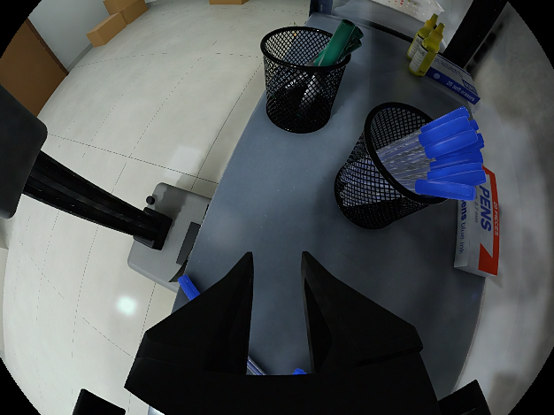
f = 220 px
Quick check: how far is the black mesh holder at (278, 122) from the blue-capped pen at (392, 153) (inches)?
Roughly 5.4 inches.
Quick check: how far is point (130, 147) from point (180, 98) (inches)?
Roughly 20.7 inches.
Quick check: how far is point (211, 270) from point (133, 355) (inches)?
Roughly 52.4 inches.
